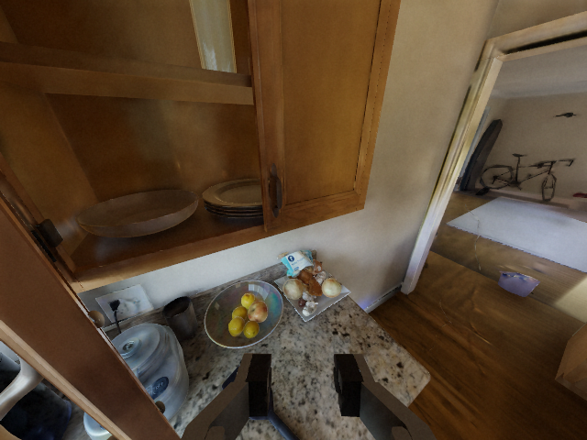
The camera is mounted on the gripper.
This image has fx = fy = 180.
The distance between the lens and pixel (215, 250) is 0.422 m.
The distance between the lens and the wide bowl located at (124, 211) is 0.502 m.
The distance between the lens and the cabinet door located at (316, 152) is 0.449 m.
